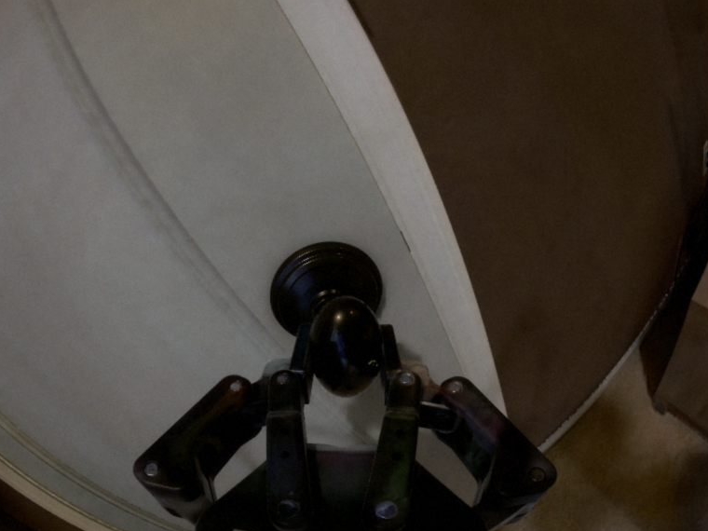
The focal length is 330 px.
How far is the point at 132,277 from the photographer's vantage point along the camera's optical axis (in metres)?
0.173

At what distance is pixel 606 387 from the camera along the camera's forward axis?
2.420 feet

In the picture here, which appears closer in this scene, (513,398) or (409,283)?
(409,283)

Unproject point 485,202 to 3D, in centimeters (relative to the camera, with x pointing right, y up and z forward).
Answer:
(13.6, 6.5, 31.3)

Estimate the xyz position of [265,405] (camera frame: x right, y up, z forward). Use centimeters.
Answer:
(-3.4, -5.4, 11.5)

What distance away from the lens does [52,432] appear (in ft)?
0.699

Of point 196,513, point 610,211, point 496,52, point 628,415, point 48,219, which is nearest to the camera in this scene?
point 196,513

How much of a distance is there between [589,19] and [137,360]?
642 millimetres

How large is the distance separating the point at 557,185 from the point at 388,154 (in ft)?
0.805

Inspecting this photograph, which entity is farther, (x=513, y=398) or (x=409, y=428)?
(x=513, y=398)

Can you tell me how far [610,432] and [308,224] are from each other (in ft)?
3.309

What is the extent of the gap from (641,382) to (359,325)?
3.541ft

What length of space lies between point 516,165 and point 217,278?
0.309 meters

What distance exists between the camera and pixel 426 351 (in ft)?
0.785

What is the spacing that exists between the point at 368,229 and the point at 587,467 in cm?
94.3

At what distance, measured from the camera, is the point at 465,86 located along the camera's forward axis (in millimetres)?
258

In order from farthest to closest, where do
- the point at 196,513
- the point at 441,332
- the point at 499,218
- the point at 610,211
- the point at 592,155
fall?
the point at 610,211 → the point at 592,155 → the point at 499,218 → the point at 441,332 → the point at 196,513

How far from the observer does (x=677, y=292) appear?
30.57 inches

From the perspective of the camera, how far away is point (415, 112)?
0.252 m

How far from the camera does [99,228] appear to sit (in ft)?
0.506

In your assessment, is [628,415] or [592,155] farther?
[628,415]

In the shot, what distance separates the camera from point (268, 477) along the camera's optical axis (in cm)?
7.5

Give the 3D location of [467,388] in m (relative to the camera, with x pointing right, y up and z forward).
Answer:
(0.043, -0.046, 0.113)
